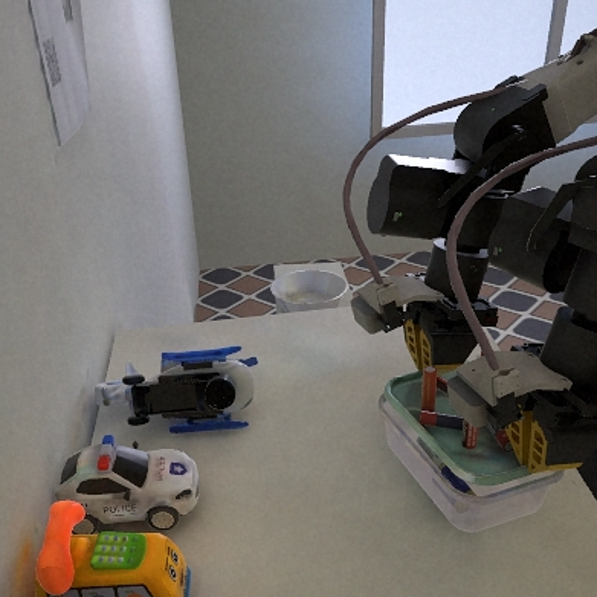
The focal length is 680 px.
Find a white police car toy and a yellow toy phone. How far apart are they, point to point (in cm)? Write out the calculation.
White police car toy: at (121, 472), depth ≈ 65.1 cm
Yellow toy phone: at (127, 588), depth ≈ 54.2 cm
Gap in the image plane ≈ 8.1 cm
Depth gap = 65.1 − 54.2 = 10.9 cm
Straight-line distance = √(gap in the image plane² + depth gap²) = √(8.1² + 10.9²) = 13.6 cm
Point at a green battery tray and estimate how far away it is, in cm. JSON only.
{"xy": [490, 466], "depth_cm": 60.6}
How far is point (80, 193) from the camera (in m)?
0.857
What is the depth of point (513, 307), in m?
2.531
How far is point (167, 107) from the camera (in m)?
2.061
